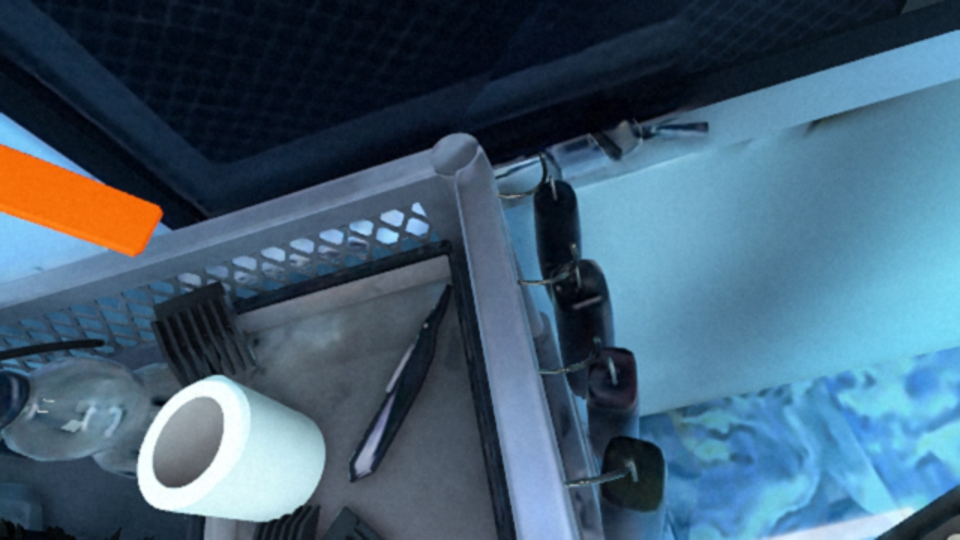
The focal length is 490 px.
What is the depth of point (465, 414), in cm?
31.9
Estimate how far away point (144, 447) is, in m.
0.27
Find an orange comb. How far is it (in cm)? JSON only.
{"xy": [107, 209], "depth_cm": 18.4}
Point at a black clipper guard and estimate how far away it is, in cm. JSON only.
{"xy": [185, 329], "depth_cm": 32.6}
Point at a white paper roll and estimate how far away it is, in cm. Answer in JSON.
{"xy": [233, 476], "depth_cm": 25.4}
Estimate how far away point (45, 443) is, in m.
0.27
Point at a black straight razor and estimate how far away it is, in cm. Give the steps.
Position in the image: (377, 435)
Opposite edges: (352, 482), (448, 306)
Size in pixels = sqrt((448 - 352)^2 + (482 - 306)^2) = 200 px
Physical size: about 13.0 cm
Depth = focal length * physical size / size in pixels = 490 * 13.0 / 200 = 31.9 cm
